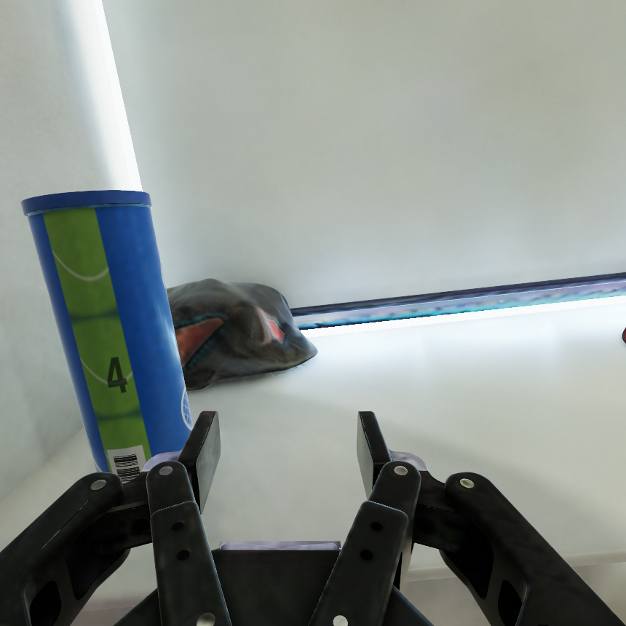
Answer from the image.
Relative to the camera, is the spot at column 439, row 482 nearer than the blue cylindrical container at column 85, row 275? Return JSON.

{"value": true}

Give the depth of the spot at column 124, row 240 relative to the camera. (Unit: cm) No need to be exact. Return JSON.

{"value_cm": 23}

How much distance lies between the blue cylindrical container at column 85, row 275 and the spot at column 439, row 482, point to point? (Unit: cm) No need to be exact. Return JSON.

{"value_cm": 21}

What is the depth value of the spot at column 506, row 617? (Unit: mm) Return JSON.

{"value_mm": 95}

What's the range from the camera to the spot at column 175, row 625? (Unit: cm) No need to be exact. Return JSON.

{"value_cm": 7}

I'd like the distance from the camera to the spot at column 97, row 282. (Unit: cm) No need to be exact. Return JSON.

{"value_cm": 22}

